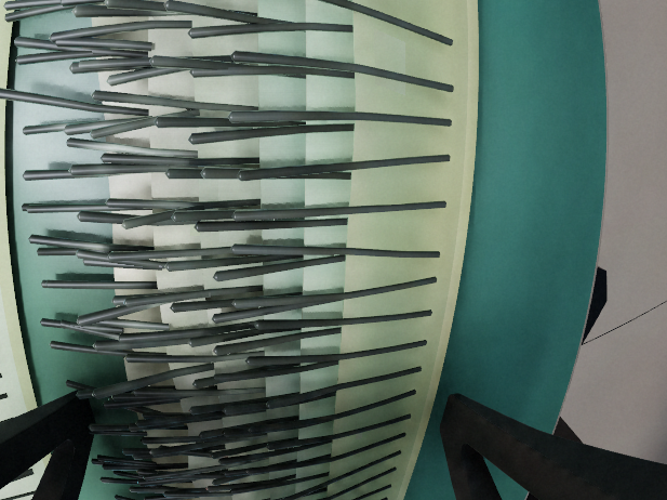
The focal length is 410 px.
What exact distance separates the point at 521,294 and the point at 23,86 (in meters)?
0.14

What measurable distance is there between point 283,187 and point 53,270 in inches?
2.30

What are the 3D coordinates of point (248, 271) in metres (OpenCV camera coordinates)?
(-0.015, 0.004, 0.072)

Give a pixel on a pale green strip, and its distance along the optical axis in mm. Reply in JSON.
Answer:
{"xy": [405, 68], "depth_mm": 70}

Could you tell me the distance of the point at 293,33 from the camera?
0.06 m

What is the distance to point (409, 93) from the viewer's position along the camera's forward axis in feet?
0.24

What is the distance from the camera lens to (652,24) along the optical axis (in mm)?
873

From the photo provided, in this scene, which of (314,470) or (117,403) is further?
(314,470)

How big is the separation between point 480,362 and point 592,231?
2.00 inches

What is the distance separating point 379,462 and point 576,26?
0.423ft

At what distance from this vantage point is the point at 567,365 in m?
0.13

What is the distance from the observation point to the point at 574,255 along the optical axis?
0.359 ft

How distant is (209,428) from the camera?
3.72 inches

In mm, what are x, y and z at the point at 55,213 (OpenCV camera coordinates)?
(-60, -6, 76)

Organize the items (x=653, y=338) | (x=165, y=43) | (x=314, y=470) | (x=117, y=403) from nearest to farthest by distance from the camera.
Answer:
(x=165, y=43), (x=117, y=403), (x=314, y=470), (x=653, y=338)

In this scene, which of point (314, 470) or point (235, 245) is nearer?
point (235, 245)

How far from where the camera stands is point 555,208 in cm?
10.1

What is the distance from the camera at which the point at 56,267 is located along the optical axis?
0.265 feet
